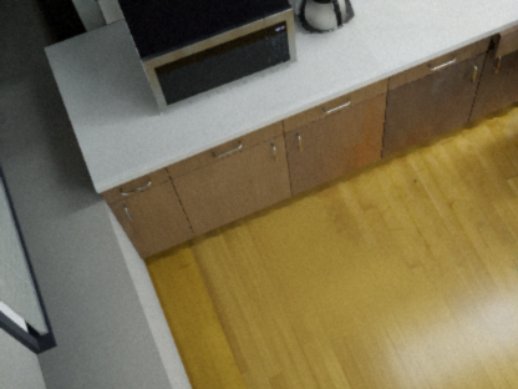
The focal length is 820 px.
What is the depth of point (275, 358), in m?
3.335
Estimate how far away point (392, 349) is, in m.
3.339
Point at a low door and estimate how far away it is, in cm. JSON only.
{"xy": [247, 172], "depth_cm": 317.9}
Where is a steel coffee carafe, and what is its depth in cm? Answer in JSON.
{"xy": [331, 10], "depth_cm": 291.5}
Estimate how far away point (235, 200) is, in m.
3.338
